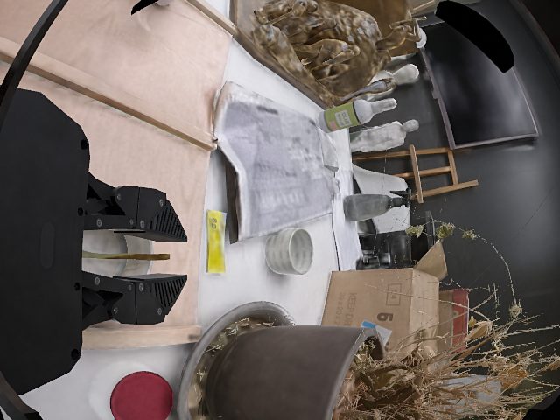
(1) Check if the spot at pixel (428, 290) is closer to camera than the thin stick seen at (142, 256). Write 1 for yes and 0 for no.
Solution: 0
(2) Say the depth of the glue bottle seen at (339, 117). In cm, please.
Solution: 68.1
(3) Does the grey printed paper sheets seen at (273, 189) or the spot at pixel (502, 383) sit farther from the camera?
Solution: grey printed paper sheets seen at (273, 189)
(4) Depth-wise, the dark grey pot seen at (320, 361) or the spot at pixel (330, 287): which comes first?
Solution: dark grey pot seen at (320, 361)
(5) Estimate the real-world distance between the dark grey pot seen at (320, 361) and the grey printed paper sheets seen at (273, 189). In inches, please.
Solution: 11.9
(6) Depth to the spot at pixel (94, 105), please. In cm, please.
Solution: 23.2
